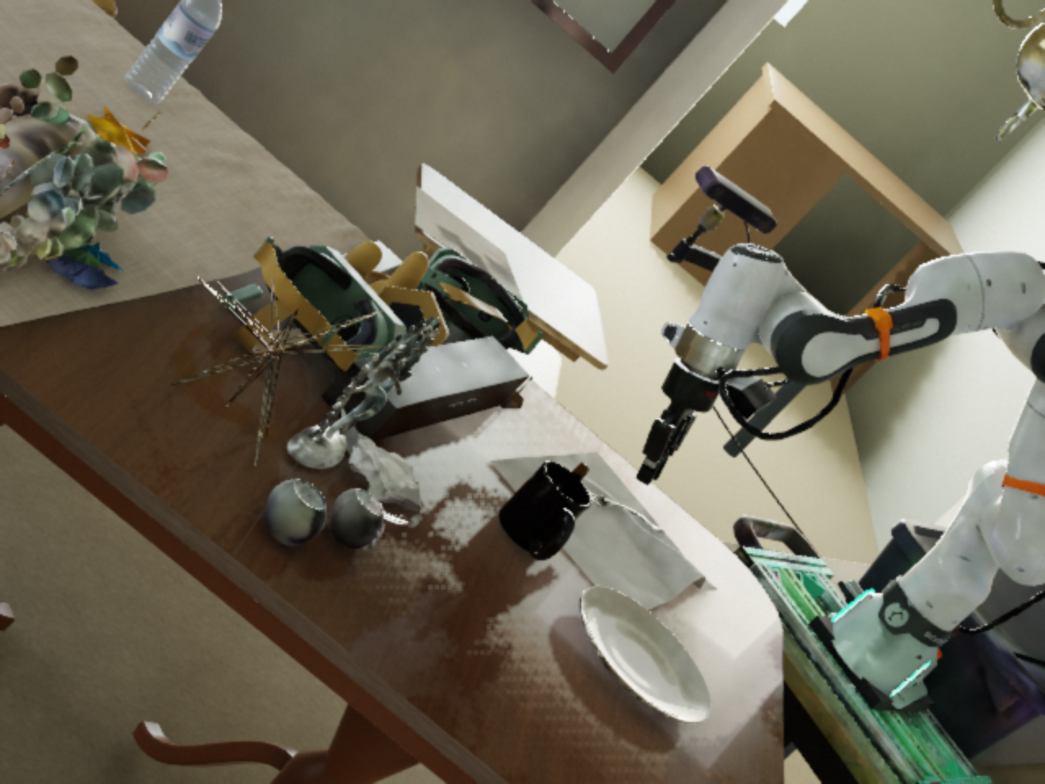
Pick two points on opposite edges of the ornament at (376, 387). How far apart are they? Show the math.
Actual span ≈ 22.6 cm
Edge pixels: (301, 463), (440, 324)
Span in pixels = √((440 − 301)² + (463 − 324)²) = 197 px
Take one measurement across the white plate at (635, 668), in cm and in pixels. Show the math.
Actual span ≈ 22.0 cm
Edge pixels: (581, 593), (706, 718)
Span in pixels = √((706 − 581)² + (718 − 593)²) = 177 px
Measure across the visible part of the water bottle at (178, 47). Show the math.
Actual span ≈ 6.3 cm
Edge pixels: (156, 31), (194, 59)
Span in pixels = √((194 − 156)² + (59 − 31)²) = 47 px
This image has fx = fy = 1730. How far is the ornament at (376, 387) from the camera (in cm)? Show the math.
Distance from the camera = focal length × actual span ÷ span in pixels = 1730 × 22.6 ÷ 197 = 198.5 cm
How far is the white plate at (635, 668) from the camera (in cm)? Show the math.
Distance from the camera = focal length × actual span ÷ span in pixels = 1730 × 22.0 ÷ 177 = 215.0 cm
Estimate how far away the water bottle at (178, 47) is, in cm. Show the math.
Distance from the camera = focal length × actual span ÷ span in pixels = 1730 × 6.3 ÷ 47 = 231.9 cm
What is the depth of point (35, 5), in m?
2.444
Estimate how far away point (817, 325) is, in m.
2.253
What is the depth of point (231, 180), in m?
2.470
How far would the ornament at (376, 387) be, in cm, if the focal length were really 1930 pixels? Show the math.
Distance from the camera = focal length × actual span ÷ span in pixels = 1930 × 22.6 ÷ 197 = 221.4 cm
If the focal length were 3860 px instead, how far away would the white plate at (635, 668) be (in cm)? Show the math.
Distance from the camera = focal length × actual span ÷ span in pixels = 3860 × 22.0 ÷ 177 = 479.8 cm
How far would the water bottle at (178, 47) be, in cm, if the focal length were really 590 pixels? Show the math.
Distance from the camera = focal length × actual span ÷ span in pixels = 590 × 6.3 ÷ 47 = 79.1 cm
